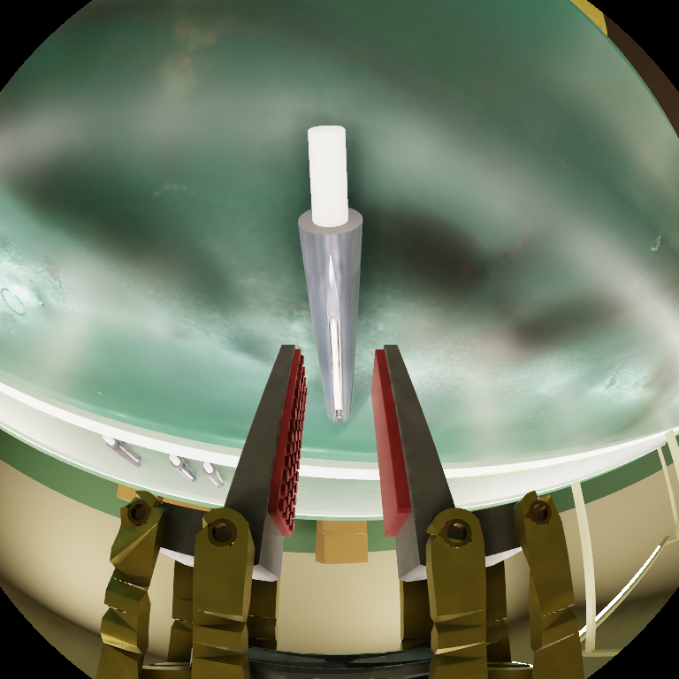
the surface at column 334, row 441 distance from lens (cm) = 21.0
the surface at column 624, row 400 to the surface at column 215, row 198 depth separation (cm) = 12.8
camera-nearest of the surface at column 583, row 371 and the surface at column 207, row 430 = surface at column 583, row 371
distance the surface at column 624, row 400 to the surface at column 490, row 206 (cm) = 30.7
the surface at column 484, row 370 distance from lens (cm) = 13.5
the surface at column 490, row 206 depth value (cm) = 6.9
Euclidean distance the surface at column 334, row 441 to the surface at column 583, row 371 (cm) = 18.6
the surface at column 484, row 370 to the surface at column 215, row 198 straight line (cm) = 13.9
